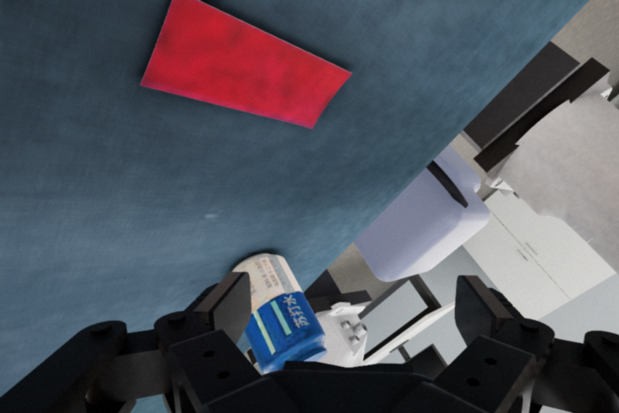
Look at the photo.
<question>Operator check: the surface at (x=528, y=16) left or right of TCP?
Options: right | left</question>
<answer>right</answer>
<question>Operator check: the red paper strip left or right of TCP?
Options: right | left</question>
<answer>left</answer>
<question>Operator check: the surface at (x=245, y=119) left or right of TCP?
Options: left | right</question>
<answer>left</answer>
<question>Operator check: the surface at (x=43, y=226) left or right of TCP?
Options: left | right</question>
<answer>left</answer>
